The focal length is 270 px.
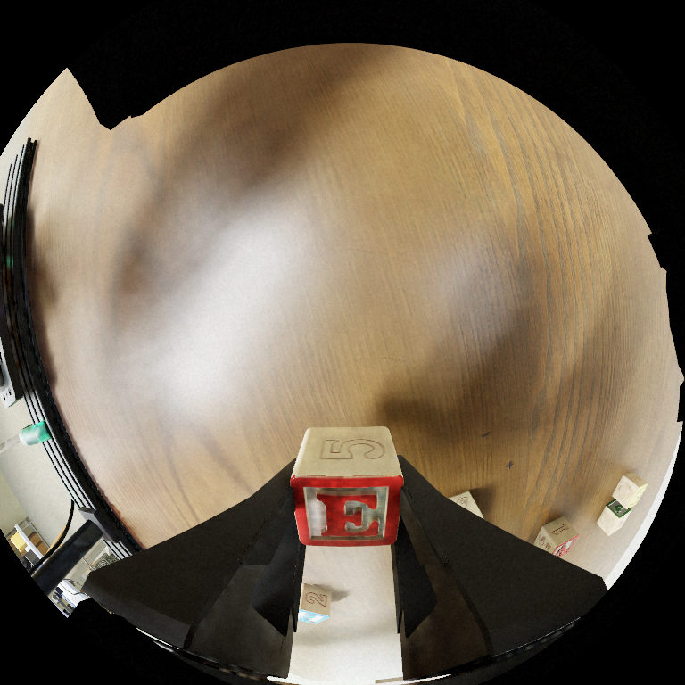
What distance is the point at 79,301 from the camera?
0.130 meters

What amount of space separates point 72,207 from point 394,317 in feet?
0.856

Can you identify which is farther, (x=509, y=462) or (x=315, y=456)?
(x=509, y=462)

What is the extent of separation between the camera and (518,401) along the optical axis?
0.136 m

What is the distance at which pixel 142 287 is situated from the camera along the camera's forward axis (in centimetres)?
12.8

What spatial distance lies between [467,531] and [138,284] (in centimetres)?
18.6

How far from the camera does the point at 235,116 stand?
0.109 m

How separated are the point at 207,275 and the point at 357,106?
0.125 meters

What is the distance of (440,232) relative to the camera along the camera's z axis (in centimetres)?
12.1

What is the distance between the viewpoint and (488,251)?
0.399ft

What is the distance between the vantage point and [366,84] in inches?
4.10

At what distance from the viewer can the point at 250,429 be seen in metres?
0.142

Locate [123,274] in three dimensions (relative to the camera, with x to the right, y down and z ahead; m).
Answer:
(-0.139, -0.043, 0.127)

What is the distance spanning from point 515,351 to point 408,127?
13.8cm

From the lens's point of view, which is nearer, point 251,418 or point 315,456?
point 315,456

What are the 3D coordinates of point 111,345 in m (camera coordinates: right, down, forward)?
(-0.158, 0.002, 0.135)

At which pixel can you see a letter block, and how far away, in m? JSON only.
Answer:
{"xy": [347, 508], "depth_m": 0.066}

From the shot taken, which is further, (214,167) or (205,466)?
(205,466)
